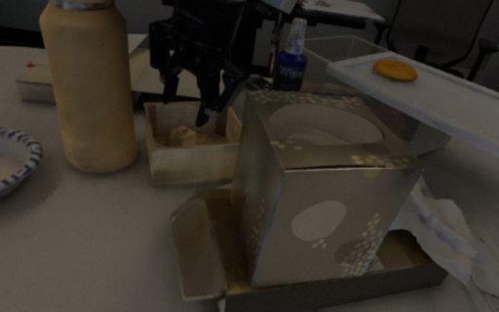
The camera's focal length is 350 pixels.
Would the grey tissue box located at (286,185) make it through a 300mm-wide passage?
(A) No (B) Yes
B
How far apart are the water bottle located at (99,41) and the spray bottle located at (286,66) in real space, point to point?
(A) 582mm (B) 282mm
B
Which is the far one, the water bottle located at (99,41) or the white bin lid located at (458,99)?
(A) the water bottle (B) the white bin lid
B
